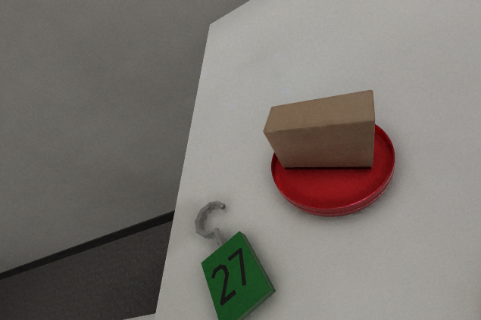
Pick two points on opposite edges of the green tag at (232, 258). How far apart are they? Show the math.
Real size ≈ 2.7 cm
Opposite edges: (204, 274), (252, 248)
Apparent size = √((252 - 204)² + (274 - 248)²) = 55 px
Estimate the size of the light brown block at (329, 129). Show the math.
Real size ≈ 4.4 cm
Opposite edges: (263, 130), (374, 129)
Apparent size = √((374 - 263)² + (130 - 129)²) = 111 px
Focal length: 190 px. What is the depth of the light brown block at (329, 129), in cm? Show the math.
Depth = focal length · real size / apparent size = 190 · 4.4 / 111 = 7.5 cm
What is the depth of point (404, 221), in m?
0.082
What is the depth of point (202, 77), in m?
0.279
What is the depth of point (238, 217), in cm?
11.6
